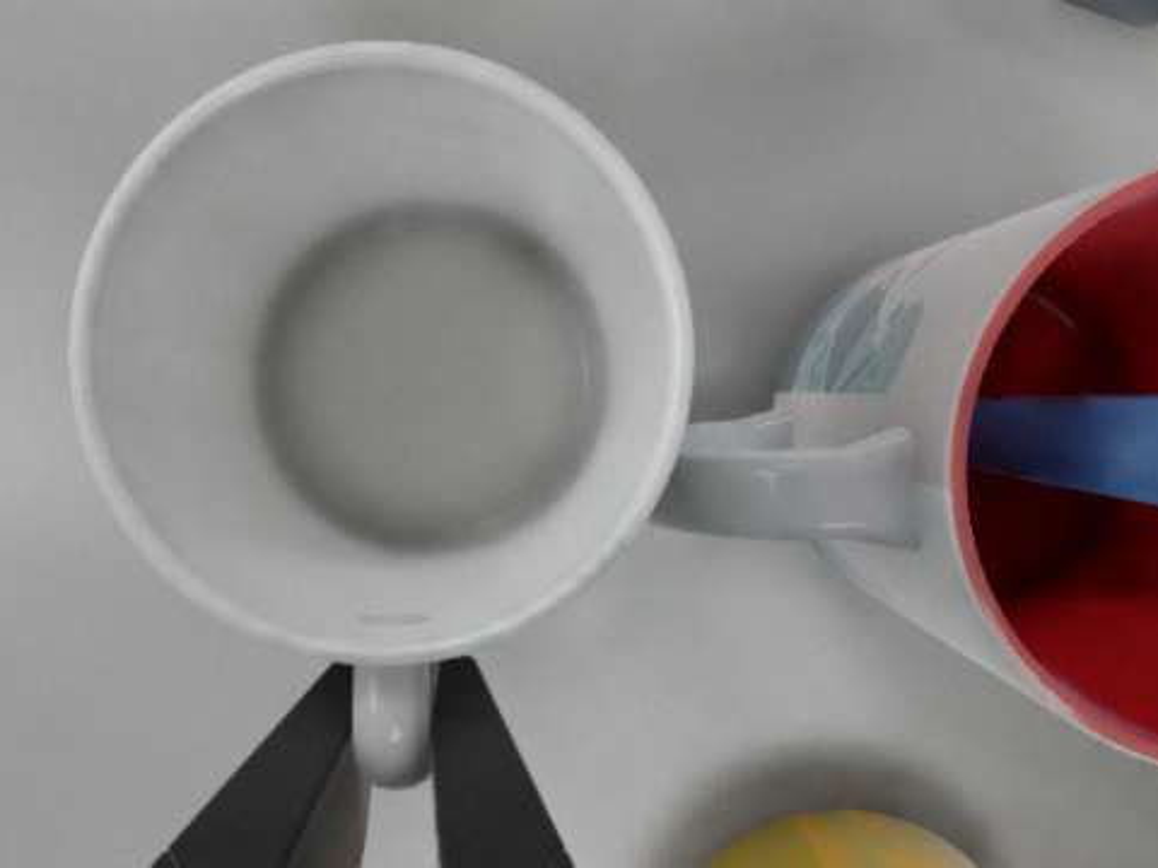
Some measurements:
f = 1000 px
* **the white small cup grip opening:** 6cm
